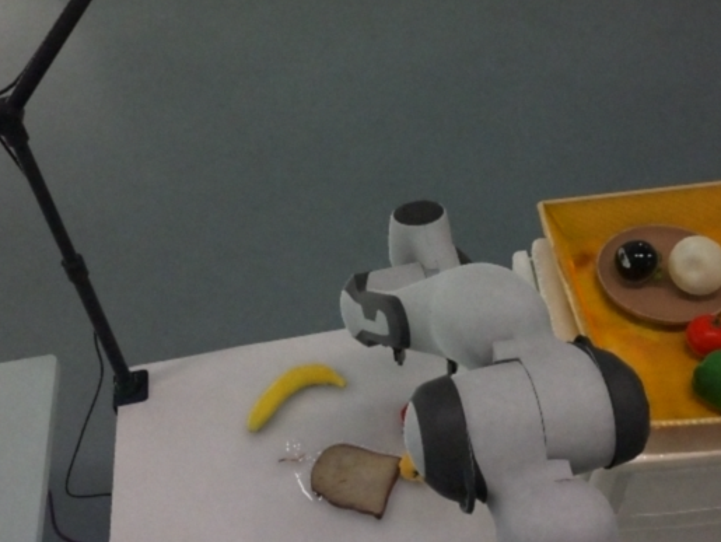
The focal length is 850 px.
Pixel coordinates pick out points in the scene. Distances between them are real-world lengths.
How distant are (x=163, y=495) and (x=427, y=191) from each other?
1.880 meters

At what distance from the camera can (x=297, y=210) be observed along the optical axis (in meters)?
3.068

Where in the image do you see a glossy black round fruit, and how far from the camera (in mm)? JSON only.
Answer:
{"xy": [627, 263], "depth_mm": 1206}

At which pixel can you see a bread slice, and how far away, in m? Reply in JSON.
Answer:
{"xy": [366, 488], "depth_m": 1.397}

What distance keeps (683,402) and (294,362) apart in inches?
29.57

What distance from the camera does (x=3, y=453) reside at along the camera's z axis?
151.4 centimetres

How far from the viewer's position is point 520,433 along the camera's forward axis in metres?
0.706

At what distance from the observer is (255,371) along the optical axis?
160.4 cm

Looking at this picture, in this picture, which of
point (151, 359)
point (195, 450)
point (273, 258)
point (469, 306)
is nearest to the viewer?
point (469, 306)

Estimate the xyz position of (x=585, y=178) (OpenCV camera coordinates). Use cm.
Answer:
(81.7, -33.5, 307.3)

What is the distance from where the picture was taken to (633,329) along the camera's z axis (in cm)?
118.9

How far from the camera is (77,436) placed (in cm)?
244.2

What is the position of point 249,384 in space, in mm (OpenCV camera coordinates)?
(-207, 212, 1583)

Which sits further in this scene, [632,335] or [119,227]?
[119,227]

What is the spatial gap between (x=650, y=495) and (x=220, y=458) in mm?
722

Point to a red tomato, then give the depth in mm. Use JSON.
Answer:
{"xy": [704, 339], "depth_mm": 1111}

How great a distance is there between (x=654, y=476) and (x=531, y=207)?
77.62 inches

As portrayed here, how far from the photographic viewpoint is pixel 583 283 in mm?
1258

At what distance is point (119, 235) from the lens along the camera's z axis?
3044 millimetres

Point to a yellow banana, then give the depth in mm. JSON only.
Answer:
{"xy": [325, 373], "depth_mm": 1552}

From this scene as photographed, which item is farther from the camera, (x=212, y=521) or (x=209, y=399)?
(x=209, y=399)
